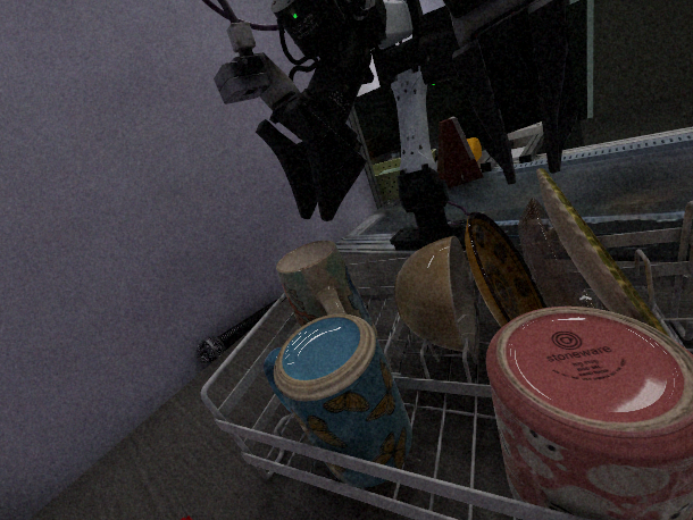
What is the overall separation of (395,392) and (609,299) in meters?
0.156

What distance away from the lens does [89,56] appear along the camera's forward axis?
1.427ft

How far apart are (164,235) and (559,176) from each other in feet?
2.940

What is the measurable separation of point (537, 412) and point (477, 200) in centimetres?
72.1

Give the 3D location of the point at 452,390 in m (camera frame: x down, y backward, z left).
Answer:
(0.115, -0.261, -0.094)

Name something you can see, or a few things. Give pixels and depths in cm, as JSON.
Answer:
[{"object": "dark reddish-brown block", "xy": [465, 164], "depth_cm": 89.8}, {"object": "white wire dish rack", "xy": [444, 488], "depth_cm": 16.7}, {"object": "beige bowl", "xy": [448, 294], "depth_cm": 24.7}, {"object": "large plate", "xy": [574, 242], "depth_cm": 18.5}, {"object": "blue mug", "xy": [327, 392], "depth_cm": 18.8}]

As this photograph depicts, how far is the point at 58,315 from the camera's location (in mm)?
420

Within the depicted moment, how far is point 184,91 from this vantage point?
0.538m

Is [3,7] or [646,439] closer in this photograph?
[646,439]

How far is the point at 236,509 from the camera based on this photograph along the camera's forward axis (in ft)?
0.980

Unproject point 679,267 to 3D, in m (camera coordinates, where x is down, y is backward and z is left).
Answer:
(0.006, -0.278, -0.313)

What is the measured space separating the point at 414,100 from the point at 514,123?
0.307 metres

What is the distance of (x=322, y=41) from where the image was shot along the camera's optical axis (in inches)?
11.58

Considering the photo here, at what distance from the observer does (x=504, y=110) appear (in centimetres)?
28.5

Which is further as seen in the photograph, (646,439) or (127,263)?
(127,263)

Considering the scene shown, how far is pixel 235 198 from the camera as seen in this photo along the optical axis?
622 mm

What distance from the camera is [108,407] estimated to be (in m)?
0.468

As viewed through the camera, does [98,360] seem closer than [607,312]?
No
